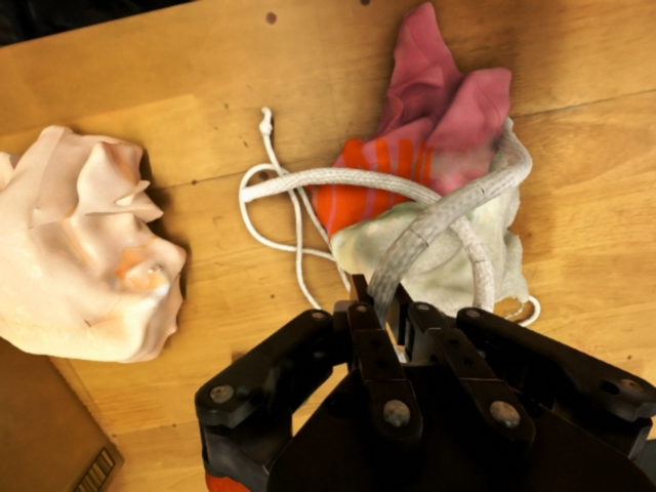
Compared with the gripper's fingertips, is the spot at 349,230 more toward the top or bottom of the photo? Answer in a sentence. The spot at 349,230 is closer to the top edge than the gripper's fingertips.
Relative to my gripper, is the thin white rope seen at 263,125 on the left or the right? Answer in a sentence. Horizontally, the thin white rope seen at 263,125 is offset from the gripper to the left.
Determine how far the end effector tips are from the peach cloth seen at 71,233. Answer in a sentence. Measured from the fingertips, the peach cloth seen at 71,233 is 23.6 cm away.
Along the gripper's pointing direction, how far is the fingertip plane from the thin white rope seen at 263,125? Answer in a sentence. In the gripper's forward direction, the gap from the tips to the thin white rope seen at 263,125 measures 13.3 cm.
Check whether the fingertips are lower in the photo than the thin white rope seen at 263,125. Yes.
